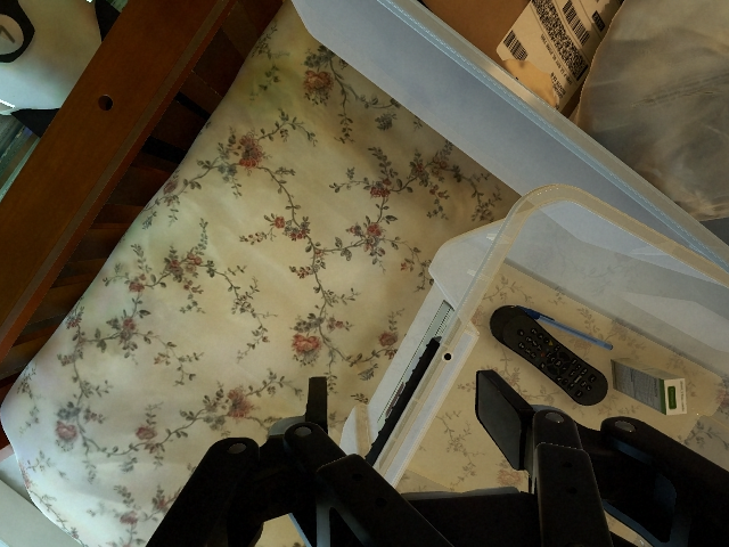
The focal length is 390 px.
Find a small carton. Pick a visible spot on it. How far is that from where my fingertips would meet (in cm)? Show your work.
Where the fingertips would meet: at (399, 388), depth ≈ 16.9 cm
Small carton: at (652, 393), depth ≈ 47.7 cm
Ahead = object depth − fingertip depth = 47.7 − 16.9 = 30.8 cm
Right of the fingertips ≈ 34.7 cm
Down from the fingertips ≈ 9.8 cm
Straight-line distance = √(ahead² + right² + down²) = √(30.8² + 34.7² + 9.8²) = 47.4 cm
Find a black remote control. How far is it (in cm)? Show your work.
Location: (580, 381)
Edges: (494, 312), (603, 398)
Span in pixels = √((603 − 494)² + (398 − 312)²) = 139 px
Physical span ≈ 19.8 cm
Distance from the camera = focal length × physical span ÷ span in pixels = 390 × 19.8 ÷ 139 = 55.6 cm
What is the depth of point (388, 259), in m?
0.508
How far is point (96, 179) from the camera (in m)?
0.380
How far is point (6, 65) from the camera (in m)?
0.371
